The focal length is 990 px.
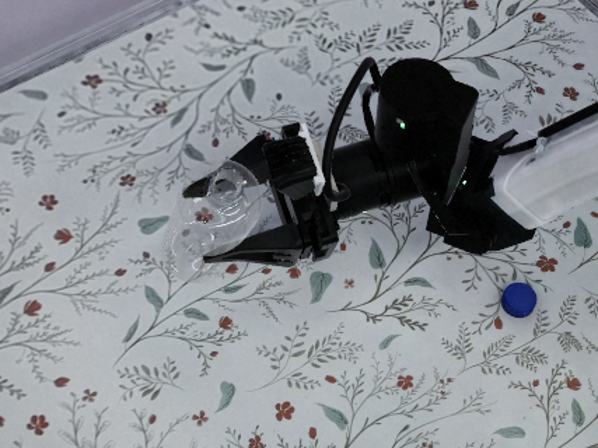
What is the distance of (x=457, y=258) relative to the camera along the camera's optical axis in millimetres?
897

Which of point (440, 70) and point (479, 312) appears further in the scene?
point (479, 312)

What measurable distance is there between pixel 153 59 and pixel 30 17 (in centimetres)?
12.6

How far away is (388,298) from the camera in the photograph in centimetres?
87.0

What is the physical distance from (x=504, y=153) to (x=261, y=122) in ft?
0.957

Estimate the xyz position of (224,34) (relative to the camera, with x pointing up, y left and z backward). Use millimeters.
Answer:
(197, 77, -1023)

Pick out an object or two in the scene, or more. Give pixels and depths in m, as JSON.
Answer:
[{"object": "blue bottle cap", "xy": [516, 305], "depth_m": 0.860}, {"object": "clear bottle", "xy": [192, 220], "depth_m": 0.720}]

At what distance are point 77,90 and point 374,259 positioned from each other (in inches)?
13.40

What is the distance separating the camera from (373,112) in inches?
38.59

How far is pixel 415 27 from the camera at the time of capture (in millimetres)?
1045

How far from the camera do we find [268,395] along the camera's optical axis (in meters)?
0.816

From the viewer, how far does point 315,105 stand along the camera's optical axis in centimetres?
98.0

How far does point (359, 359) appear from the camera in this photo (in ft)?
2.749

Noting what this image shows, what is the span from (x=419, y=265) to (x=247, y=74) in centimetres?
26.9

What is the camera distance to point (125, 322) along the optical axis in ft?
2.765

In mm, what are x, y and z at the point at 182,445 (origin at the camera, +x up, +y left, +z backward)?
(-177, 93, -789)

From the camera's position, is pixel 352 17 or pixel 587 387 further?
pixel 352 17

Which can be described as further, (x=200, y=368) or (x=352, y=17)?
(x=352, y=17)
